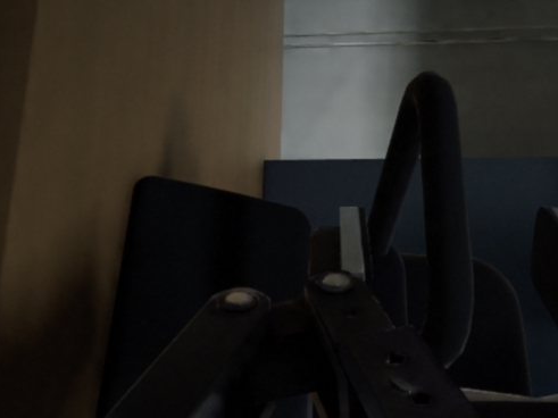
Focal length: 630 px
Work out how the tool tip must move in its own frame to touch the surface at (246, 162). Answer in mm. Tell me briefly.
Move 99 mm left, 105 mm down and 342 mm forward.
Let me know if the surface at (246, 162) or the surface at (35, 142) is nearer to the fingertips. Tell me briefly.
My pick is the surface at (35, 142).
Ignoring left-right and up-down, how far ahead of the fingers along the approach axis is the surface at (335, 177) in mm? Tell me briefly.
Estimated 422 mm.
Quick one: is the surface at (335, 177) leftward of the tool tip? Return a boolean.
True
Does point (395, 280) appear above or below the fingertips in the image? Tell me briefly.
In the image, point (395, 280) is below the fingertips.
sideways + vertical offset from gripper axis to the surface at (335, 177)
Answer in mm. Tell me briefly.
You'd move 23 mm left and 148 mm down.
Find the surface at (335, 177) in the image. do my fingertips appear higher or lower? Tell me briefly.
In the image, the fingertips appear lower than the surface at (335, 177).
